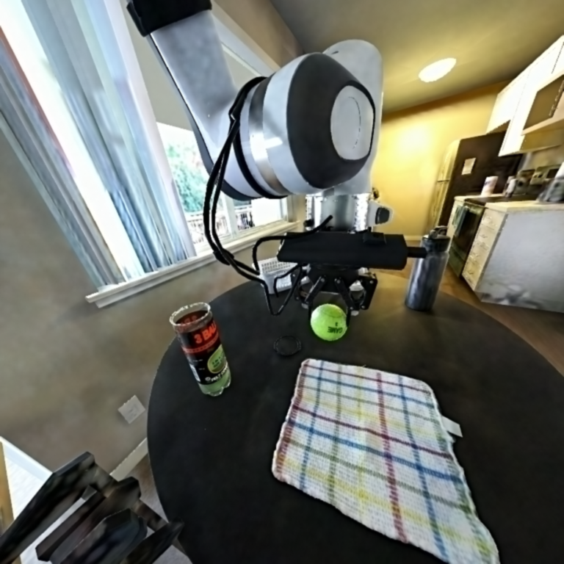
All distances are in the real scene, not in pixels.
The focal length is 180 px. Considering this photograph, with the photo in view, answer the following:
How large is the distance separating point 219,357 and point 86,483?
0.720 ft

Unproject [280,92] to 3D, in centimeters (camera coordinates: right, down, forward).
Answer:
(-0.1, -13.3, 12.6)

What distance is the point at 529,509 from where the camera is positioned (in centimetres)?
24.2

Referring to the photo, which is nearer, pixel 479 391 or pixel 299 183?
pixel 299 183

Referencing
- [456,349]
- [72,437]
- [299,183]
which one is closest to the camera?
[299,183]

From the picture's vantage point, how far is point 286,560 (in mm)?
225

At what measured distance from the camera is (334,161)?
0.478 feet

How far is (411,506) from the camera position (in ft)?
0.821

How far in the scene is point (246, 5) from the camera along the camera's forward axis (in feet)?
3.691

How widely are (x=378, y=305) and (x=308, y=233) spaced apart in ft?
2.021

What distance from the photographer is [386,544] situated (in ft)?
0.750

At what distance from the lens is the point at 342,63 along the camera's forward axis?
0.152 metres

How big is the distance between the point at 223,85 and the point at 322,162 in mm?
145

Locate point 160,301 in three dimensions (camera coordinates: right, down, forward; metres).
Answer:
(-0.626, 0.100, 0.924)

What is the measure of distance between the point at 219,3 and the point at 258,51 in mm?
321

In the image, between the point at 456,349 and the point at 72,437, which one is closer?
the point at 456,349

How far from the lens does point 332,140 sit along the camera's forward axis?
13.5cm
